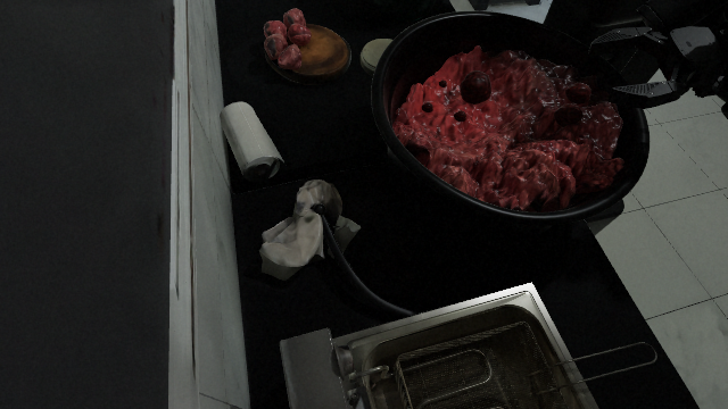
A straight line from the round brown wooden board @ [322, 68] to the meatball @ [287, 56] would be 10 centimeters long.
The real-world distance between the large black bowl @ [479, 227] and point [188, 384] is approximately 57 centimeters.
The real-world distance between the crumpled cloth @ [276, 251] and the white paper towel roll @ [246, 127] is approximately 32 centimeters.
